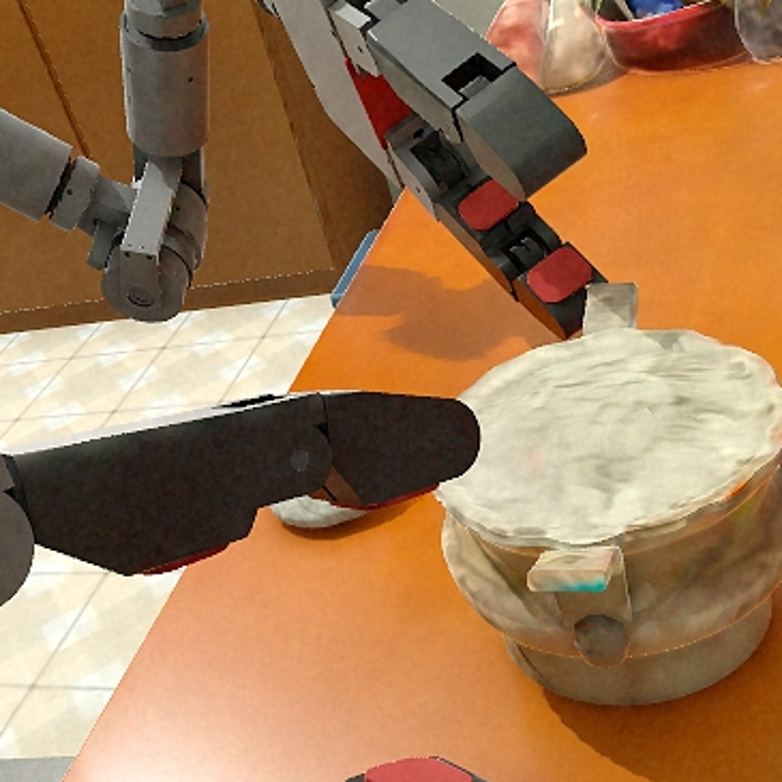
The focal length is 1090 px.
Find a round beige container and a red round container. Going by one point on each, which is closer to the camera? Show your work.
Round beige container: pixel (583, 538), depth ≈ 42.9 cm
Red round container: pixel (639, 46), depth ≈ 114.0 cm
Depths: 42.9 < 114.0
Closer to the camera: round beige container
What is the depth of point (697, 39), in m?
1.11
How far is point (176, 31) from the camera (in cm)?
86.6
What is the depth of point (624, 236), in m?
0.88
